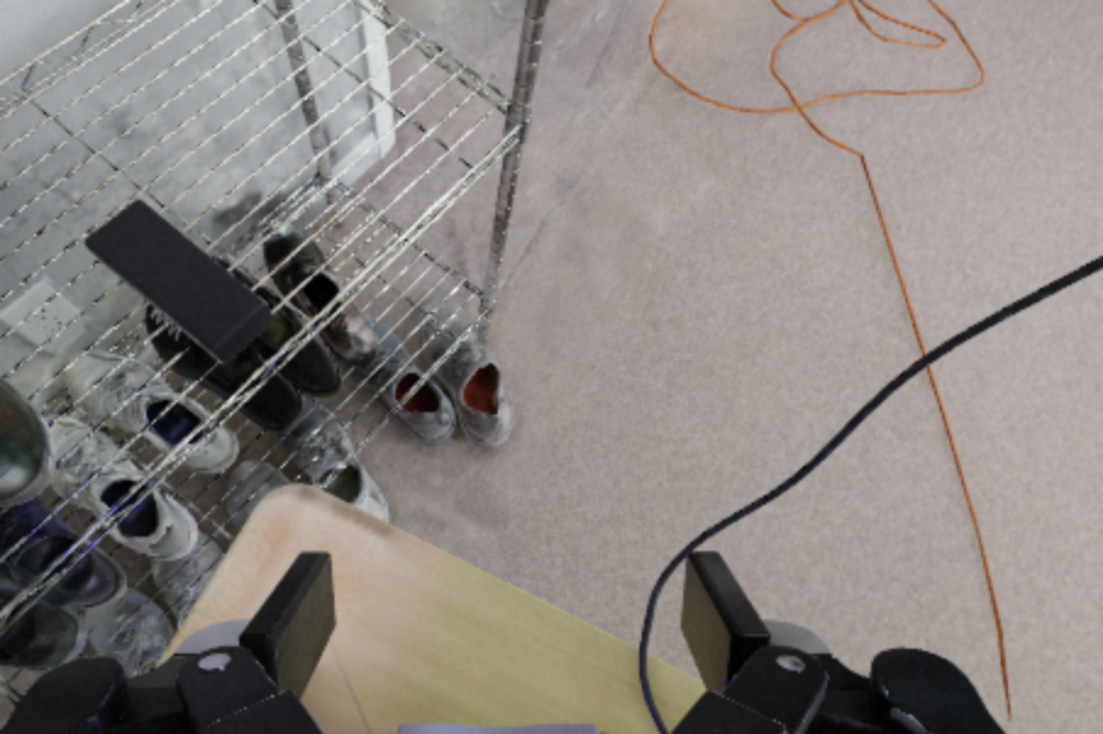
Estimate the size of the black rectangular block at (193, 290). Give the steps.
Actual size: about 16.2 cm
Opposite edges: (110, 220), (253, 341)
Apparent size = sqrt((253 - 110)^2 + (341 - 220)^2) = 187 px
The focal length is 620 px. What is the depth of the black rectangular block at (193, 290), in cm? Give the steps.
Distance = focal length * actual size / apparent size = 620 * 16.2 / 187 = 53.7 cm
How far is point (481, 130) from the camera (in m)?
1.373
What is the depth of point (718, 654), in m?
0.123
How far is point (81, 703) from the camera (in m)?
0.095
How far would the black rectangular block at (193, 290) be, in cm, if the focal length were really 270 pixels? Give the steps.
Distance = focal length * actual size / apparent size = 270 * 16.2 / 187 = 23.4 cm
